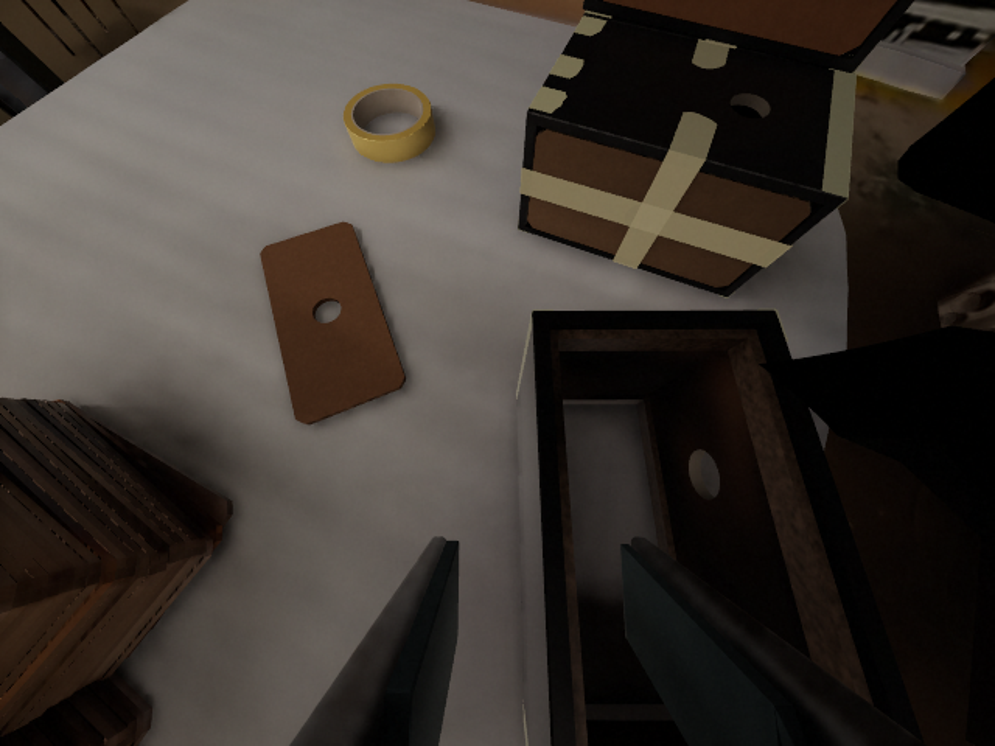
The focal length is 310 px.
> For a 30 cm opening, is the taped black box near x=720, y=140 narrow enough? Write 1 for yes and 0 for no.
1
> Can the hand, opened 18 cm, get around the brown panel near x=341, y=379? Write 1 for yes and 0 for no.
1
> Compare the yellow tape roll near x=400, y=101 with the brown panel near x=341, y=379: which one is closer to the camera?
brown panel
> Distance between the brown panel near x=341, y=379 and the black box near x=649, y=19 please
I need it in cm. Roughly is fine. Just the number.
38
